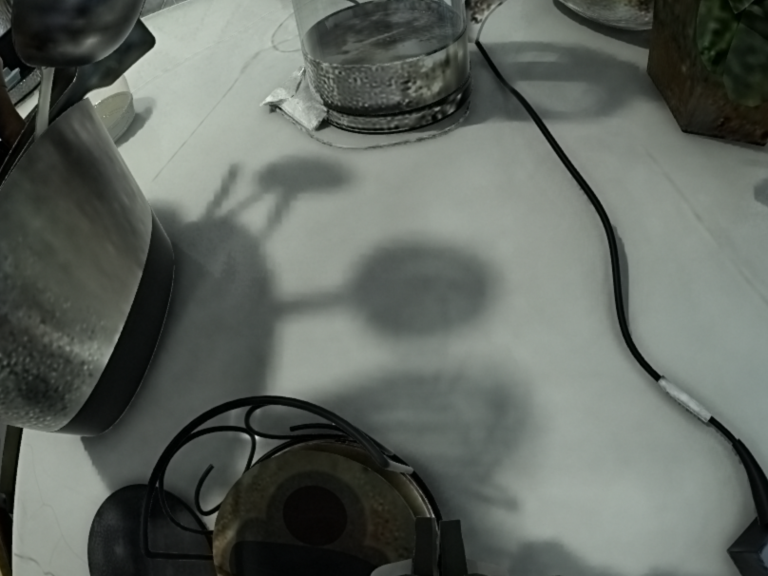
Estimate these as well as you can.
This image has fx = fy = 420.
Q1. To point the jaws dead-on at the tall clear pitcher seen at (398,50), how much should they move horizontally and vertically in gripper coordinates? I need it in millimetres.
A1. To center the tall clear pitcher seen at (398,50) on the tool axis, the gripper moves 26 mm left and 268 mm up.

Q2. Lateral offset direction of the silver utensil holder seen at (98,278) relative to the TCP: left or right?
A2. I'd say left.

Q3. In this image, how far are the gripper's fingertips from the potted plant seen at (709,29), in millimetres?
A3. Roughly 339 mm.

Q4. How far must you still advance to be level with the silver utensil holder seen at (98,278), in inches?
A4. The silver utensil holder seen at (98,278) is 2.0 in ahead.

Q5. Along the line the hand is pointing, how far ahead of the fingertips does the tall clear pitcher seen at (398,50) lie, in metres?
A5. Roughly 0.133 m ahead of the tips.

